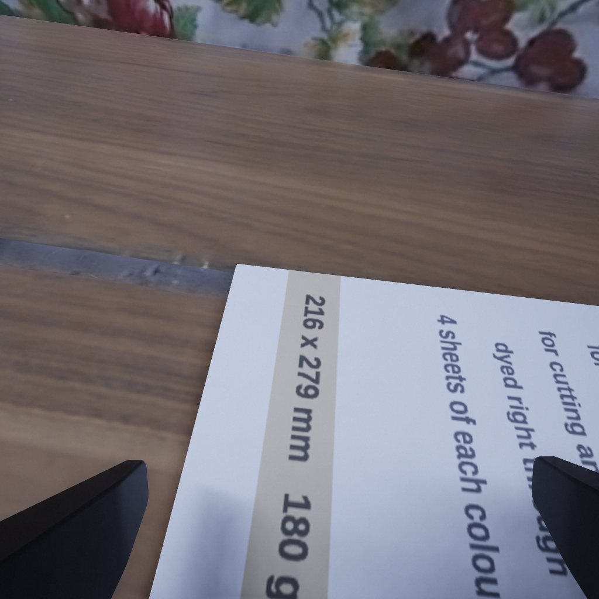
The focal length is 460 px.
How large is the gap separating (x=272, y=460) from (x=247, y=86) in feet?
0.94

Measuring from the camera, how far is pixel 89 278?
201 millimetres

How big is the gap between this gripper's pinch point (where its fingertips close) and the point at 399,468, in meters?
0.04

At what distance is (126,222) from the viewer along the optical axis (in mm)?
227

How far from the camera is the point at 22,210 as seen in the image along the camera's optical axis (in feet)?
0.74

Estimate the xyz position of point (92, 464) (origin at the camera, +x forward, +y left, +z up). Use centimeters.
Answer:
(14.8, 6.6, -5.3)

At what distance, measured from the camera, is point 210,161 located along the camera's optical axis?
0.881 ft

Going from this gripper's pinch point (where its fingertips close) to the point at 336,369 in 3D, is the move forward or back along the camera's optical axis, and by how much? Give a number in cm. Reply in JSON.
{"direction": "forward", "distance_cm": 5.8}

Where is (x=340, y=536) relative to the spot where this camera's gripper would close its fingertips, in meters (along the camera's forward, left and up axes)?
(0.022, -0.002, -0.024)

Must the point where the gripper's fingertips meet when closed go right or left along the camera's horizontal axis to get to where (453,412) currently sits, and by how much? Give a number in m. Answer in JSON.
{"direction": "right", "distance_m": 0.043}

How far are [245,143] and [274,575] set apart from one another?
238mm

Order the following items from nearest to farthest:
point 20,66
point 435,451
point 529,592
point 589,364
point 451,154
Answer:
point 529,592 → point 435,451 → point 589,364 → point 451,154 → point 20,66

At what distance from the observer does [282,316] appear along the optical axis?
0.18m

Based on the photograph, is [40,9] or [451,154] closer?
[451,154]

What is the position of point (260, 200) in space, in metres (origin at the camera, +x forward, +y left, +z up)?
(0.247, 0.021, 0.053)

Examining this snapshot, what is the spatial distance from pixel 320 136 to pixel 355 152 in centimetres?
2.8

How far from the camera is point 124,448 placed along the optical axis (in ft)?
0.50

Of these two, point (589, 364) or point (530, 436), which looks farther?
point (589, 364)

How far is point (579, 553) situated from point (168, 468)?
114 millimetres

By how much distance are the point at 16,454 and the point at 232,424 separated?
71 mm

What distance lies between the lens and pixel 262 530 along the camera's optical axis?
0.13m

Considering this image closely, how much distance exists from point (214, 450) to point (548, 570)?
0.10m

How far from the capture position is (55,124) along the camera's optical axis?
28.2 centimetres

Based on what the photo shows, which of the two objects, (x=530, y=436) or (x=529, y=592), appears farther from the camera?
(x=530, y=436)

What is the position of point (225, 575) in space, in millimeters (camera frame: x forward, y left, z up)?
(118, 19, -71)

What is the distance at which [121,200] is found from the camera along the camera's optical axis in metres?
0.24

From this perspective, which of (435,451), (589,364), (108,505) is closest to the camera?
(108,505)
